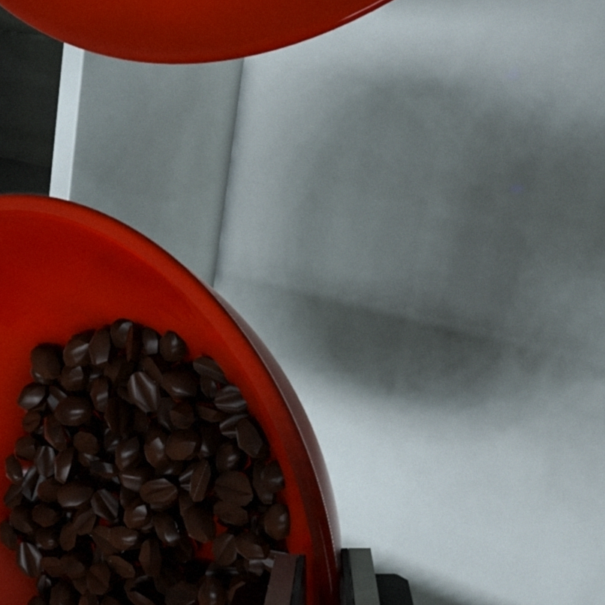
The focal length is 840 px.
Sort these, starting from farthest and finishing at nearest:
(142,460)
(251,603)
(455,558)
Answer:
(455,558)
(142,460)
(251,603)

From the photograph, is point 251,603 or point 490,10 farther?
point 490,10

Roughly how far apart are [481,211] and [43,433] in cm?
23.5

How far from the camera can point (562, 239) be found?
37.6cm

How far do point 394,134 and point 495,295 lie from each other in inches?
3.68

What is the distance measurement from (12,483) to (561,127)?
269 millimetres

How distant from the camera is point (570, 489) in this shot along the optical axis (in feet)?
1.259

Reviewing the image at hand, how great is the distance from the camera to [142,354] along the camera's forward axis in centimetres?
22.1

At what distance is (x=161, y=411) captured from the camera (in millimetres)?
210

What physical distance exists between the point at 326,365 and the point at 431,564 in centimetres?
11.4

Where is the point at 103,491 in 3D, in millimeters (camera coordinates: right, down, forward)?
(-52, 49, 222)

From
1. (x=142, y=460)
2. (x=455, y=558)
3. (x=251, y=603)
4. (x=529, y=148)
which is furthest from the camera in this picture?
(x=455, y=558)

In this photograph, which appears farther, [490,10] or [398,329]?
[398,329]

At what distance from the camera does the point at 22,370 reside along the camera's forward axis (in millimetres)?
235

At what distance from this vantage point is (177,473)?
8.36 inches

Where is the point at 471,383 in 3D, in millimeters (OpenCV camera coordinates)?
(81, 39, 404)

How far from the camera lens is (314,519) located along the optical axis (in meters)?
0.150

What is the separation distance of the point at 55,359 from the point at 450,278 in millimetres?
227

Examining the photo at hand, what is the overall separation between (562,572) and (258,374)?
0.291 meters

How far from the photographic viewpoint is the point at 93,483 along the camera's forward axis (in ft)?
0.740

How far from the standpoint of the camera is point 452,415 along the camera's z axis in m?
0.410

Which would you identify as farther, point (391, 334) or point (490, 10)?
point (391, 334)

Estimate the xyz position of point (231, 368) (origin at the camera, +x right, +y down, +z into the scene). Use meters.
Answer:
(-0.016, 0.015, 0.190)
